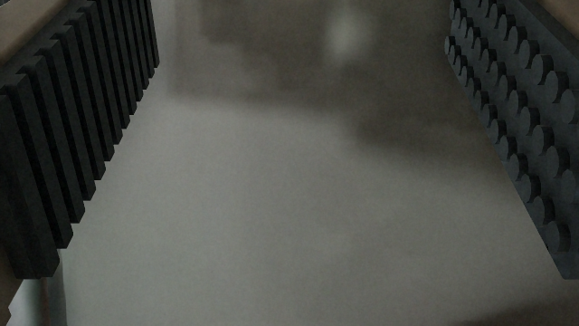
The depth of pixel (391, 67) is 12 centimeters.
The estimated depth of pixel (490, 50) from the camera is 8 centimeters.
Pixel (121, 90) sits 8 centimeters from the camera.
